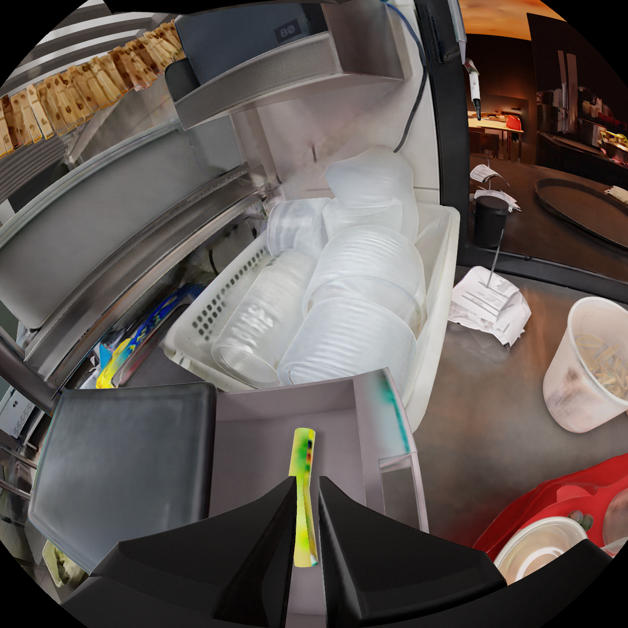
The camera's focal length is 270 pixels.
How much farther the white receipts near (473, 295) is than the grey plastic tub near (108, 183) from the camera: 9 cm.
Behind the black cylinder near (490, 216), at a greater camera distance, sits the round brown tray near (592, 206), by 6 cm.
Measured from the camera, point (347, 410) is 18 cm away.
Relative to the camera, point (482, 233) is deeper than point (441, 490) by 16 cm.
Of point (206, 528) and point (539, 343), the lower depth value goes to point (206, 528).
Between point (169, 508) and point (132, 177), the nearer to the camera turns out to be point (169, 508).
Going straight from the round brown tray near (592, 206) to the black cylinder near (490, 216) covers 50 cm.
